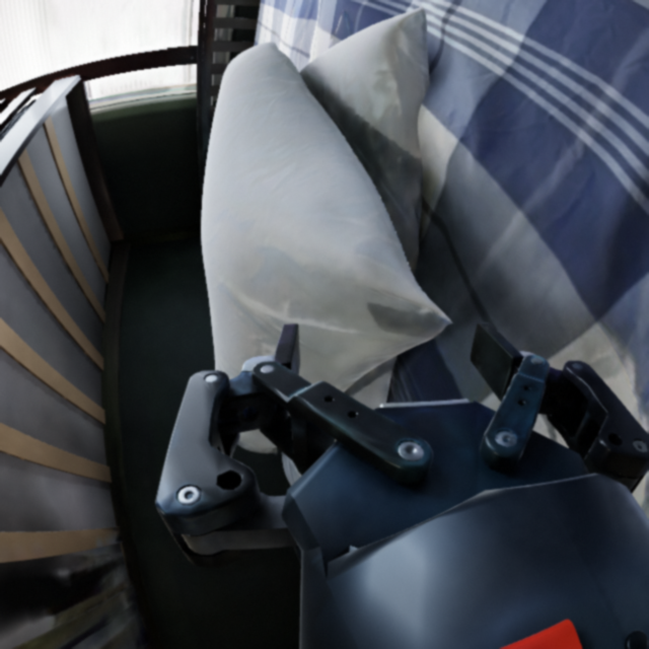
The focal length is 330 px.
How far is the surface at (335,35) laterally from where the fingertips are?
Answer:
1.4cm left
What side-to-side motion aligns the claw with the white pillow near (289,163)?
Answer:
5.6cm left
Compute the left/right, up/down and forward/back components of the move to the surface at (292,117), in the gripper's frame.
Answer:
5.7cm left, 13.1cm up, 14.1cm forward
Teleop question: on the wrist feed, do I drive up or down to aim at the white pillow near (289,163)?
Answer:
up
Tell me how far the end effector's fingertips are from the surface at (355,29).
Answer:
~37.4cm
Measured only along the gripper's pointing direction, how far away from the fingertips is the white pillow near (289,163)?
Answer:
~10.0cm
